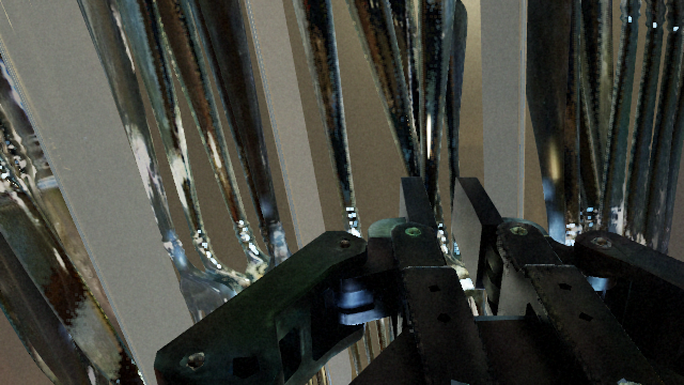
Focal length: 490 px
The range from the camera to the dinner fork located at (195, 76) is 6.8 in.
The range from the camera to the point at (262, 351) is 3.4 in.
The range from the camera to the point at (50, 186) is 7.1 in.
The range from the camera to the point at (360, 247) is 4.7 in.
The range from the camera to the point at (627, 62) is 6.0 in.
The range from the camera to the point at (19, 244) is 7.3 in.
